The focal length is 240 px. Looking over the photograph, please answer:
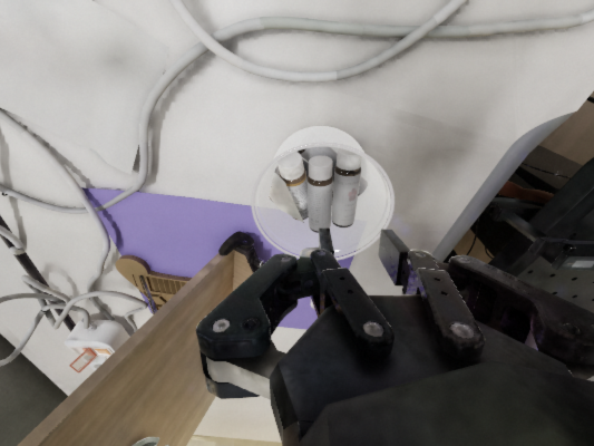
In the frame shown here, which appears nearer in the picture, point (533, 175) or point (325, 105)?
point (325, 105)

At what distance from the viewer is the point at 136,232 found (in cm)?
32.1

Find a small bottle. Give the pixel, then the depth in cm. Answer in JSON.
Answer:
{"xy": [346, 219], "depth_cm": 23.7}

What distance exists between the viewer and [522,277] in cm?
29.5

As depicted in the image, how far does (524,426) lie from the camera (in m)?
0.029

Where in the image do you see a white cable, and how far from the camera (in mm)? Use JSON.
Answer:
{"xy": [144, 124], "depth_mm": 220}

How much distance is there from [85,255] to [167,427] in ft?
0.858

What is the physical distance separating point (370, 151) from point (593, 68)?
0.183 meters

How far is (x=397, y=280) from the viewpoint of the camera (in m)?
0.136

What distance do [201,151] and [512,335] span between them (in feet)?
0.888

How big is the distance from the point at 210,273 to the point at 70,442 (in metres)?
0.145

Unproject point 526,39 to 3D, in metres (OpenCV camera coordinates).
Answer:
(0.179, -0.143, 0.183)

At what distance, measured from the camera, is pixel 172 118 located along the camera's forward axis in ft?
0.768

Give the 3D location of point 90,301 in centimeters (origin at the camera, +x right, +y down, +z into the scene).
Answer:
(-35.5, 13.5, 42.8)

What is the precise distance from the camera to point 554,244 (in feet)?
0.793

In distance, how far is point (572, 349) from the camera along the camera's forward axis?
0.071 meters

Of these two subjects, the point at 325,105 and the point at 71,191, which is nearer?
the point at 325,105

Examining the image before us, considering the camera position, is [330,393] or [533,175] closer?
[330,393]

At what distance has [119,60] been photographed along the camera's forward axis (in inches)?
8.14
